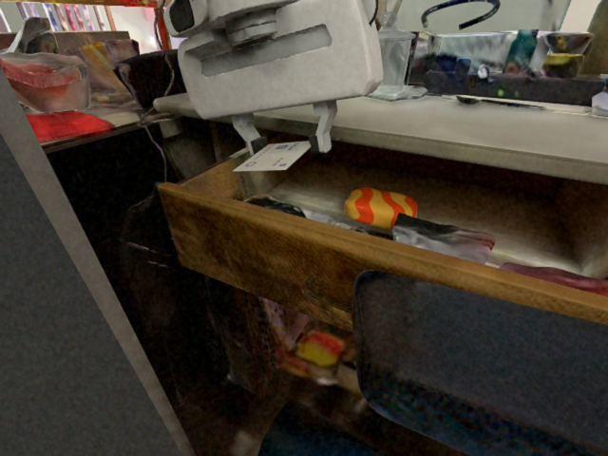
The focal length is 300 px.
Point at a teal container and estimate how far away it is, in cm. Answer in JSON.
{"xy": [513, 61], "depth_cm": 47.2}
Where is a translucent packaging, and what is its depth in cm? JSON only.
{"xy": [38, 82], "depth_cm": 44.8}
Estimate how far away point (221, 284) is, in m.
0.618
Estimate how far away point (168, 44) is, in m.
1.069
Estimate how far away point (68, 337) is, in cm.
8.2
